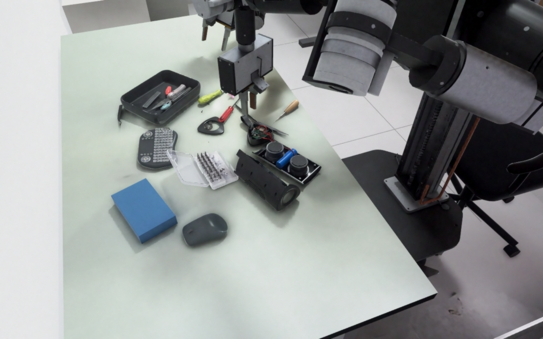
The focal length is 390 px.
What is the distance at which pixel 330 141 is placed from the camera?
217.0cm

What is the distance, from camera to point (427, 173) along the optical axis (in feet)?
4.308

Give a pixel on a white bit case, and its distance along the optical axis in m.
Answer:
(199, 164), 0.948 m

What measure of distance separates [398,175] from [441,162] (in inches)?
8.46

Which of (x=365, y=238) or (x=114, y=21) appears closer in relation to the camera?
(x=365, y=238)

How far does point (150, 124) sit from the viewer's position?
107.5 centimetres

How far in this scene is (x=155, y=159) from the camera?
0.953 meters

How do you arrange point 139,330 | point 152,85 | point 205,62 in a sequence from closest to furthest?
1. point 139,330
2. point 152,85
3. point 205,62

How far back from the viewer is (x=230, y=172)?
94.1 cm

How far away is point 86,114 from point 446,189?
5.408 ft

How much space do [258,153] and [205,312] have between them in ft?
1.397

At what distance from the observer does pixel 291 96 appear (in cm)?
116.9

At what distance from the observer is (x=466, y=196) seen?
1704mm

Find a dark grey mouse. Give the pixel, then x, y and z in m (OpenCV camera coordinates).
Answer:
(201, 233), at (-0.145, 0.132, 0.793)

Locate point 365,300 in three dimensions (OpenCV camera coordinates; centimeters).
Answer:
(17.6, 24.5, 72.0)

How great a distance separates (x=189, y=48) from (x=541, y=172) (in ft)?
4.376

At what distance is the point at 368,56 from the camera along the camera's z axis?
494 mm

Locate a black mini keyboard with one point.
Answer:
(162, 142)

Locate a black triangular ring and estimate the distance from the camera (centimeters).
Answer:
(200, 128), 105.5 centimeters

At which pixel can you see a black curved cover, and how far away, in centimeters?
[254,175], 87.1 centimeters

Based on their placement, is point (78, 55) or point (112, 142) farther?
point (78, 55)

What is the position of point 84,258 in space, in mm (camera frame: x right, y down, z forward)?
(-378, 181, 779)
